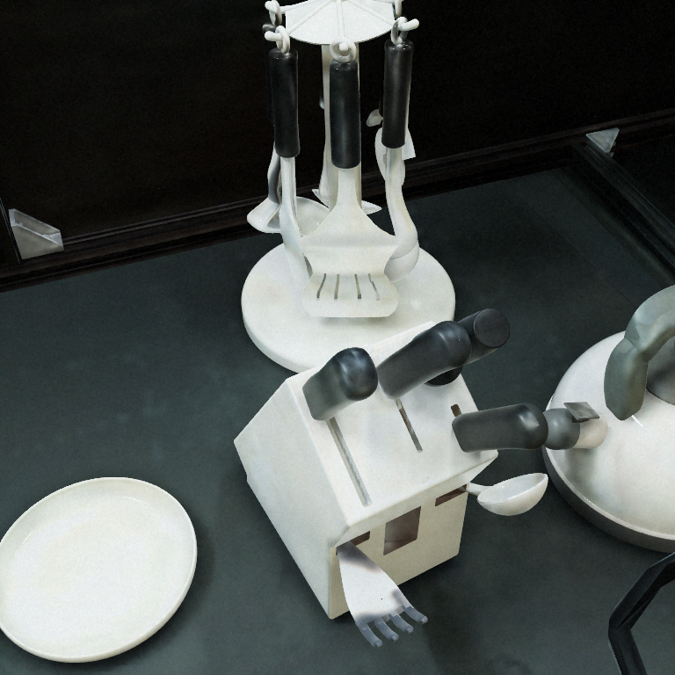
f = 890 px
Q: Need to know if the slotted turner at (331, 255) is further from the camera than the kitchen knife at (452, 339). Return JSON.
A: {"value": true}
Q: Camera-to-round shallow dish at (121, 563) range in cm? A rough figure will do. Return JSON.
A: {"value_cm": 44}
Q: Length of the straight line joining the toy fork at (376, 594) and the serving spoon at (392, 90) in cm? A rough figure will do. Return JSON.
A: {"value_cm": 25}
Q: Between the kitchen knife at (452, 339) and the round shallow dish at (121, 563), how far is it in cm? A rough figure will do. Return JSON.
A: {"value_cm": 23}
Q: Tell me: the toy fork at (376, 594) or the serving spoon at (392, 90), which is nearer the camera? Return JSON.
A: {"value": "toy fork"}
